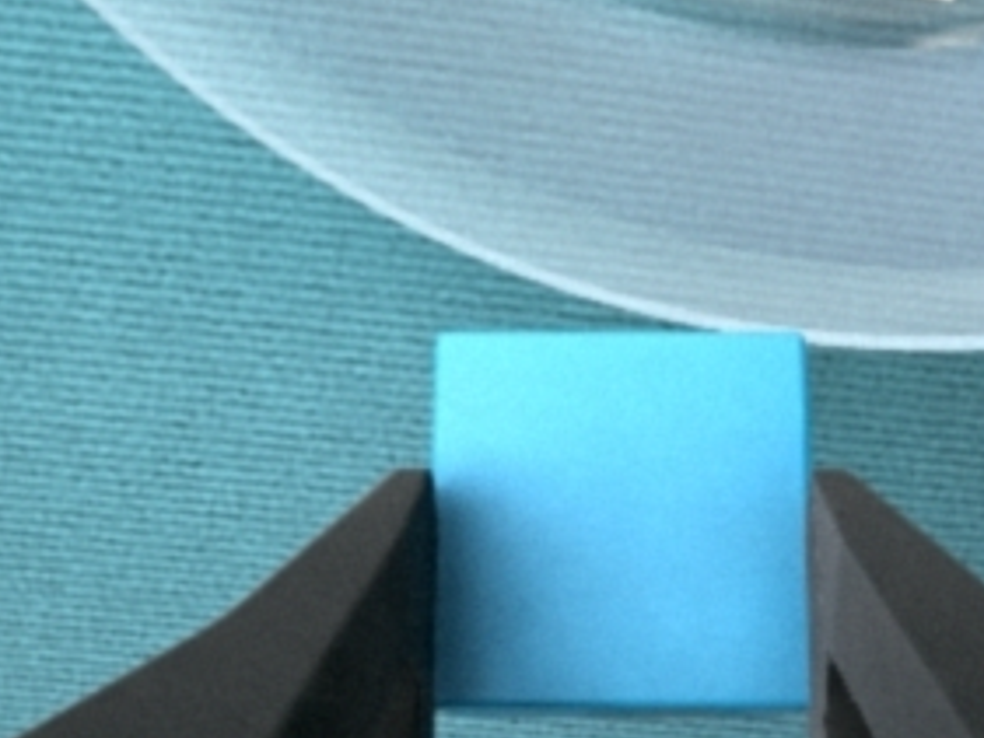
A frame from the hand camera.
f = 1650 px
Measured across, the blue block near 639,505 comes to 2.8 centimetres.
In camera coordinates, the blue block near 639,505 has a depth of 12.5 centimetres.
